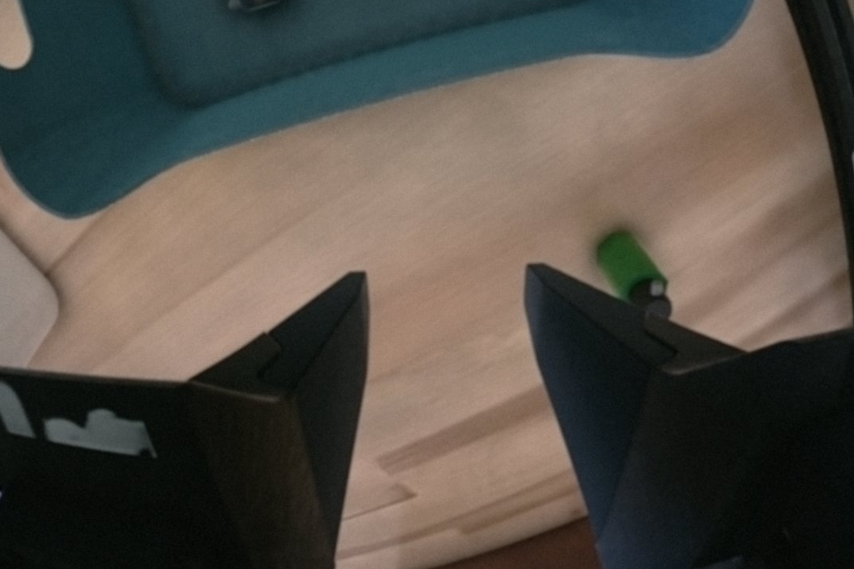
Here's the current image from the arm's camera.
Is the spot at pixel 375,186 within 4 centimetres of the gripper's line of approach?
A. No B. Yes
B.
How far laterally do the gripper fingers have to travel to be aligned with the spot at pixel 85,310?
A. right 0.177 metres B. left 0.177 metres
B.
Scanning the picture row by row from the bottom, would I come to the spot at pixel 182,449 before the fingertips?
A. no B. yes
B.
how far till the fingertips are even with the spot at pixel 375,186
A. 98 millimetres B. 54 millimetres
A.
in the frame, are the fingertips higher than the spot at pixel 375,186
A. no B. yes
A.
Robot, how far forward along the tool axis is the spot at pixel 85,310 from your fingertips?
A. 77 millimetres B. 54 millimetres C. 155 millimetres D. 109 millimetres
D.
